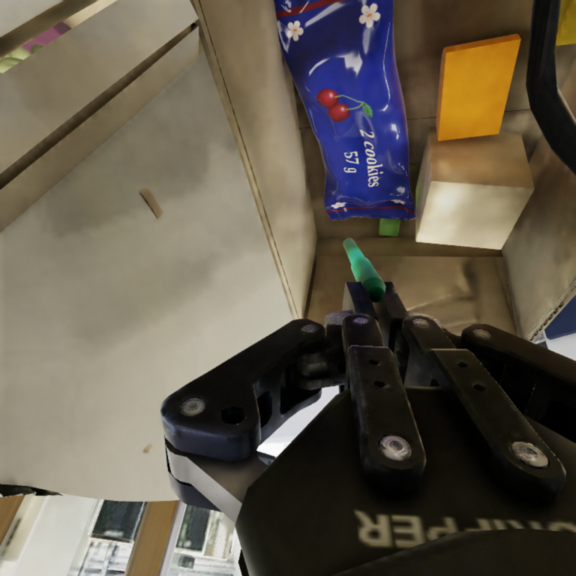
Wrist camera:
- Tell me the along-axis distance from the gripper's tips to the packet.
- 7.8 cm
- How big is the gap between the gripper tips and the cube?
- 9.7 cm
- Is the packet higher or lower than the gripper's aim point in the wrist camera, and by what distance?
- up 6.9 cm
